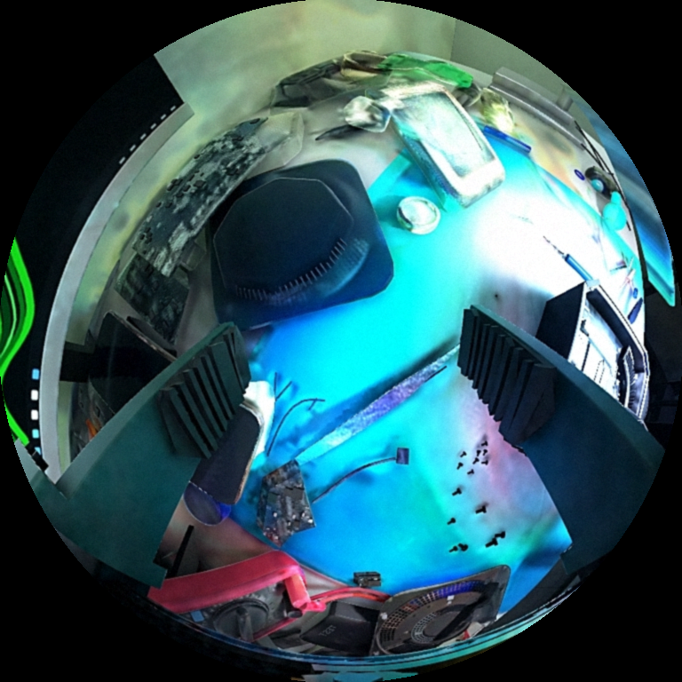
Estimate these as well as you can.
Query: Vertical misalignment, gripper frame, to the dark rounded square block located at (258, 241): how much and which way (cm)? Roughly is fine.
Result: up 4cm
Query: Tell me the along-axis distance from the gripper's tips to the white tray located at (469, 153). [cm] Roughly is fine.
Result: approx. 14cm
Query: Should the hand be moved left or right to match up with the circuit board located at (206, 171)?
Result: left
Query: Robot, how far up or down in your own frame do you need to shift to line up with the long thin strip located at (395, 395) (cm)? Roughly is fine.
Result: down 5cm
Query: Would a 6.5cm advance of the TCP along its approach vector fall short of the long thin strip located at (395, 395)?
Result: nope
